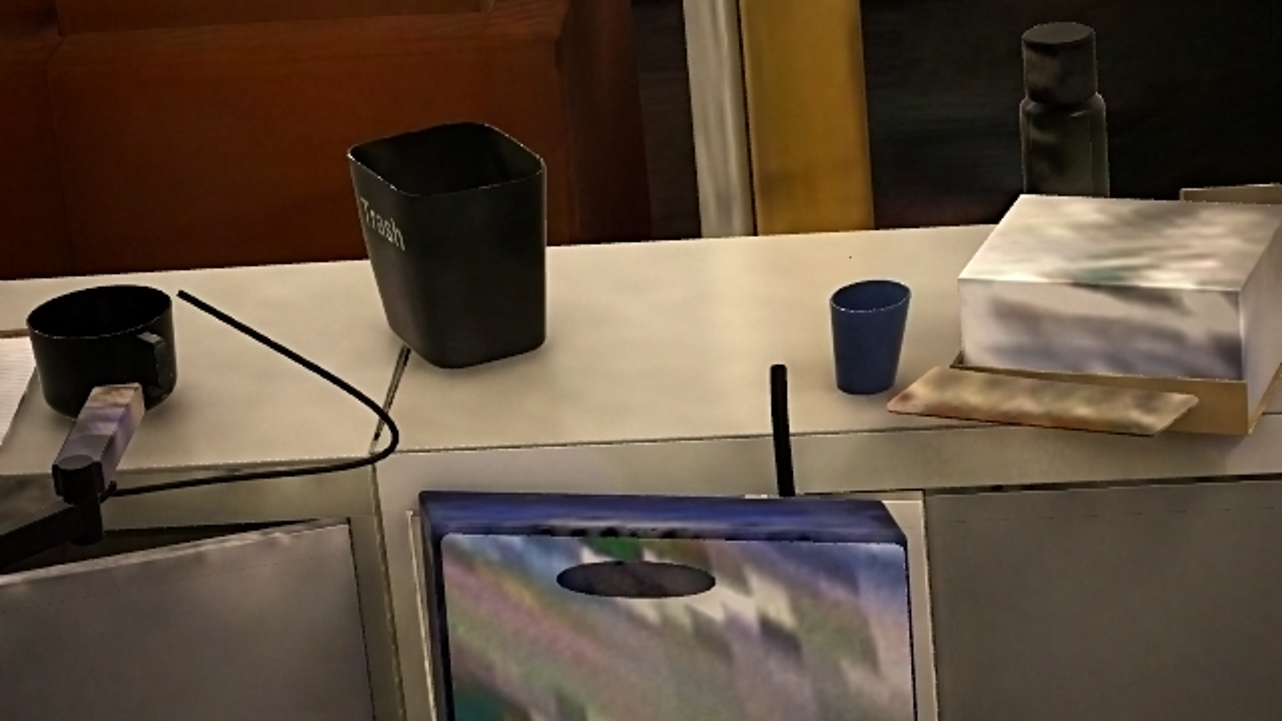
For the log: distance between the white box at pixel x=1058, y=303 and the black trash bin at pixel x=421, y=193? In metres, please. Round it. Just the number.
0.7
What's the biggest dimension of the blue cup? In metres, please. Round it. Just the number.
0.1
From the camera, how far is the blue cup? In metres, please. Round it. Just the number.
3.5
